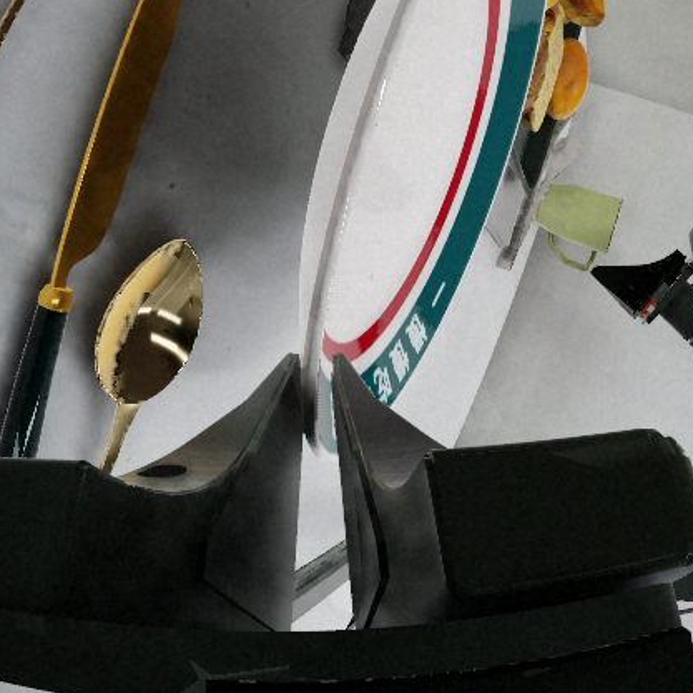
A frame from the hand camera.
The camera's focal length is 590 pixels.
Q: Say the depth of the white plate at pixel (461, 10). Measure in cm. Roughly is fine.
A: 17 cm
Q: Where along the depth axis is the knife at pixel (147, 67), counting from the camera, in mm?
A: 144 mm
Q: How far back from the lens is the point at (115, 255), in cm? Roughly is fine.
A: 17 cm
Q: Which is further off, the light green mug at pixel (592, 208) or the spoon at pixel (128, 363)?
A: the light green mug
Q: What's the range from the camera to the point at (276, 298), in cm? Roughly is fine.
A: 27 cm
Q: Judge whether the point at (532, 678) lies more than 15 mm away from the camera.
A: yes
